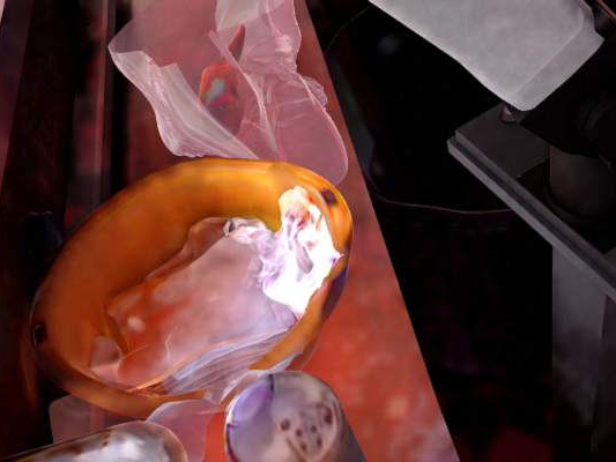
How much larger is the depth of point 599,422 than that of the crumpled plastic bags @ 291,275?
4.9 inches
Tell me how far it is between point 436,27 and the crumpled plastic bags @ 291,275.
9.9 inches
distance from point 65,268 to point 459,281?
25.7 inches
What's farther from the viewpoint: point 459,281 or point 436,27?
Point 459,281
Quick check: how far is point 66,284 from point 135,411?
5.7 inches
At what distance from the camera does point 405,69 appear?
52.8 inches
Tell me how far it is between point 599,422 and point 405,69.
32.9 inches
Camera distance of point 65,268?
22.1 inches
